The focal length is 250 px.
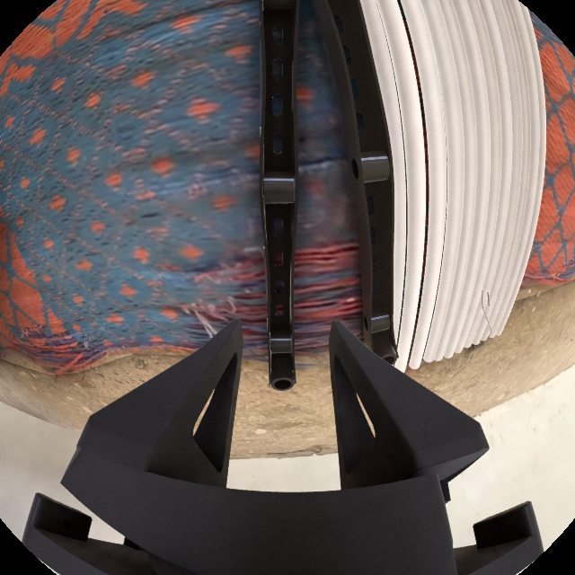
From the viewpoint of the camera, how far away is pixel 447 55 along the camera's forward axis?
0.276ft

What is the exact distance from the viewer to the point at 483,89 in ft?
0.306

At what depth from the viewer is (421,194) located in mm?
138

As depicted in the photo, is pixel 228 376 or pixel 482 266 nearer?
pixel 228 376

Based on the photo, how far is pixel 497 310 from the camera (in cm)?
20.6

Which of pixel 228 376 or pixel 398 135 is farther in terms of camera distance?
pixel 398 135

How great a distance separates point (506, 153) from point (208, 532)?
240mm

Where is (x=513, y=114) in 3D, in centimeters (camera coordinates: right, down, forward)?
(16.7, -12.8, 10.2)

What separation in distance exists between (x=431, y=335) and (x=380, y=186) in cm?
15.8

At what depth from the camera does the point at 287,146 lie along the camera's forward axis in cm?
12.9

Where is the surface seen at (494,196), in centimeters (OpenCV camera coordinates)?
(15.6, -6.9, 13.8)

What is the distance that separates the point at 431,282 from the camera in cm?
17.9

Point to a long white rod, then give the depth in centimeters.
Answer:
(415, 167), 12.9 centimeters

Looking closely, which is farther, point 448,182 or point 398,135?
point 448,182

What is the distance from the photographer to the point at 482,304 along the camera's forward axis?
0.653ft

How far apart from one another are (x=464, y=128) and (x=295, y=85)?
0.113 metres

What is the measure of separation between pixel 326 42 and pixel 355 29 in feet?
0.064

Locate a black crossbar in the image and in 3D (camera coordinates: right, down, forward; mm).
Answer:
(275,167), at (-7, -69, 135)

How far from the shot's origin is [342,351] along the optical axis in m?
0.085
